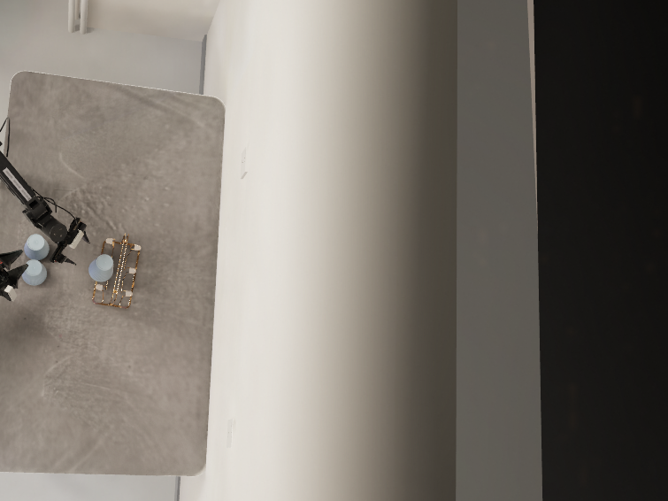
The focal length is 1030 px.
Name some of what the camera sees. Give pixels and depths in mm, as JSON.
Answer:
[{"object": "gold wire cup holder", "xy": [107, 240], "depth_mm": 3532}, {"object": "blue cup", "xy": [98, 273], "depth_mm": 3533}]

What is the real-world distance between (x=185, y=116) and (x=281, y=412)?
1.65 meters

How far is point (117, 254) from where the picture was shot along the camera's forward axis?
3675mm

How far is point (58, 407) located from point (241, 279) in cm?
84.4

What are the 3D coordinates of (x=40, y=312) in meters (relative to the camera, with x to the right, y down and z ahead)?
(-1.016, 0.213, 3.569)

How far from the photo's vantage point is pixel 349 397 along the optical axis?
6.463 ft

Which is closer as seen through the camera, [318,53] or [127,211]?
[318,53]

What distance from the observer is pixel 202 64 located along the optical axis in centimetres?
464.3

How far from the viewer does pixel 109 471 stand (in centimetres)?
351.9

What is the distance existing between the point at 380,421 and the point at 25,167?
2293 mm

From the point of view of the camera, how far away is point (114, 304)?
3.63 meters

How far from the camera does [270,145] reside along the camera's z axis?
2.96 meters

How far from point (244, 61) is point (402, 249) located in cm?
195.9

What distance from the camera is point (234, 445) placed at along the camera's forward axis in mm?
3109

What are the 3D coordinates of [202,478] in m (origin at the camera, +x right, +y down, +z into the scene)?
(-0.468, 0.809, 3.662)

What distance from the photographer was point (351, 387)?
195.9cm

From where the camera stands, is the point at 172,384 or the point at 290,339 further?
the point at 172,384

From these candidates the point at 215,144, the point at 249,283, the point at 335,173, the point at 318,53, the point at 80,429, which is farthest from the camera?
the point at 215,144
